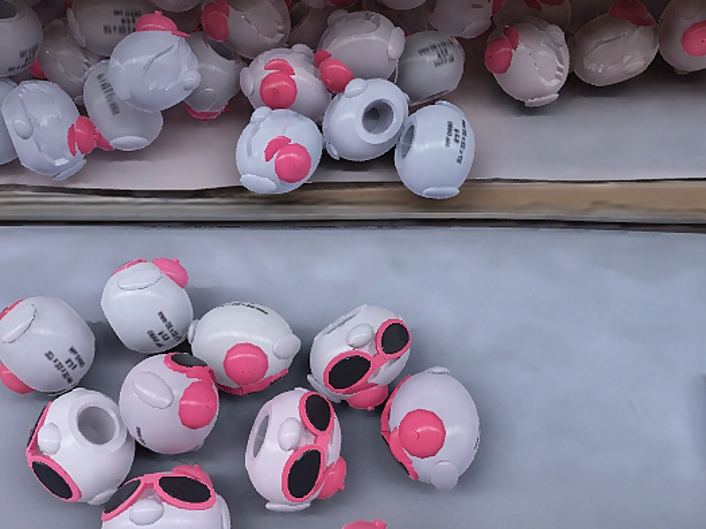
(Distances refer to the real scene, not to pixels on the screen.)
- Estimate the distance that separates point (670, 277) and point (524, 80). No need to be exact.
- In the real scene, point (670, 277) and point (524, 80) are separated by 7 cm, point to point.
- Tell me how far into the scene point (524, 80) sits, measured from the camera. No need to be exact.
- The z-distance from the camera to point (524, 80) is 19 cm.
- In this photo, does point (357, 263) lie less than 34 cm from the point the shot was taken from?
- Yes
